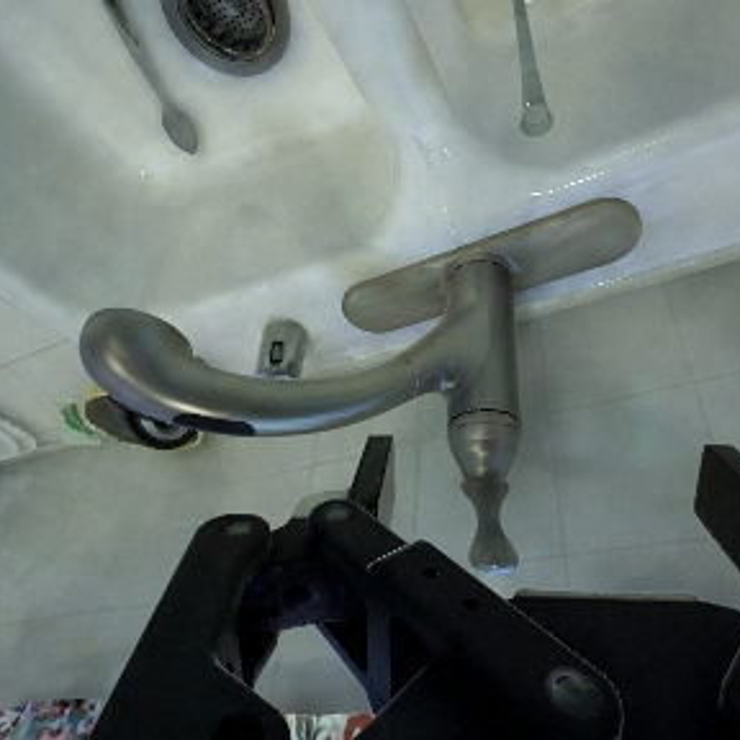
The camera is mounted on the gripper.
[request] For the faucet @ (155, 371), what's the left/right correction for the gripper? Use cm.
[reply] left by 17.7
[request] Must the jaws be moved left so they line up with point (417, 345)? Write 1 for yes and 0 for no.
[reply] 1
[request] Fingertips: closer than 20 centimetres to point (417, 314)? Write 1 for yes and 0 for no.
[reply] 0
[request] How far forward, along the gripper's axis, is point (417, 345) from the tips of the jaws? Use cm.
[reply] 21.3
